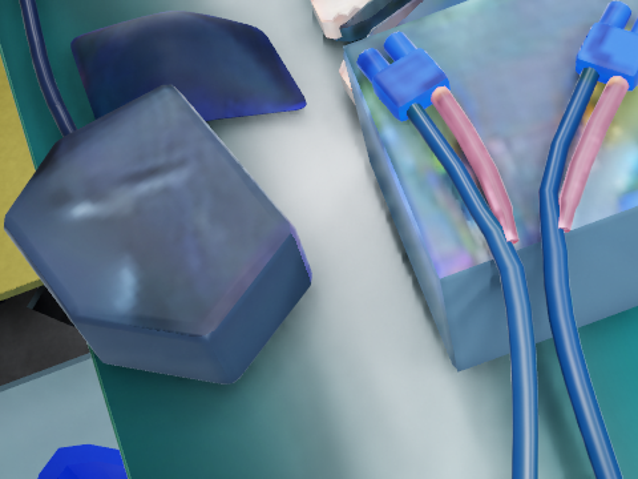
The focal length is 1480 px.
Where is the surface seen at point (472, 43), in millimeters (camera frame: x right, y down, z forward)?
(46, -59, 444)

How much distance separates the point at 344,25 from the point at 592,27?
0.397ft

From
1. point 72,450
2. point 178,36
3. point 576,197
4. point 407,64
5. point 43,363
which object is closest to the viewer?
point 576,197

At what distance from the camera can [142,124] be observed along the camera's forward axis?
483 mm

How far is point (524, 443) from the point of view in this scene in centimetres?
38.9

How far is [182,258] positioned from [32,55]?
0.133 meters

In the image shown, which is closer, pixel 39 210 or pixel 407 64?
pixel 407 64

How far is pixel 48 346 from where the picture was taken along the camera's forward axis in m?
1.218

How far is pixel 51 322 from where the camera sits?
4.029 feet

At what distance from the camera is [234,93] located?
20.60 inches

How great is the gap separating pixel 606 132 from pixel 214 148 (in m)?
0.127

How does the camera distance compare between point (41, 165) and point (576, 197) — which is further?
point (41, 165)

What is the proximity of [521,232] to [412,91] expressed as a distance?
2.04 inches

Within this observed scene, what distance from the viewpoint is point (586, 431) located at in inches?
15.44

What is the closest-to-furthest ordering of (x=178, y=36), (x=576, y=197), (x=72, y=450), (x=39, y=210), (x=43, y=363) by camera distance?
(x=576, y=197)
(x=39, y=210)
(x=178, y=36)
(x=72, y=450)
(x=43, y=363)

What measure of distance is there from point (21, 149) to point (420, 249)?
0.769 m

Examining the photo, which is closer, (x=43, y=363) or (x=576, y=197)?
(x=576, y=197)

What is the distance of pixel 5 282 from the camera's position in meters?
1.094

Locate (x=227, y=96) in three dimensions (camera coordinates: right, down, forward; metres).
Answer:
(-0.032, -0.051, 0.524)

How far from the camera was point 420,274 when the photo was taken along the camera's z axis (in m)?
0.464

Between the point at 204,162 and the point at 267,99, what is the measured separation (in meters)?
0.059

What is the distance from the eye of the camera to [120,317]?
45.3 centimetres

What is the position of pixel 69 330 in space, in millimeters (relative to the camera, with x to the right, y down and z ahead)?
(-206, 75, 1222)
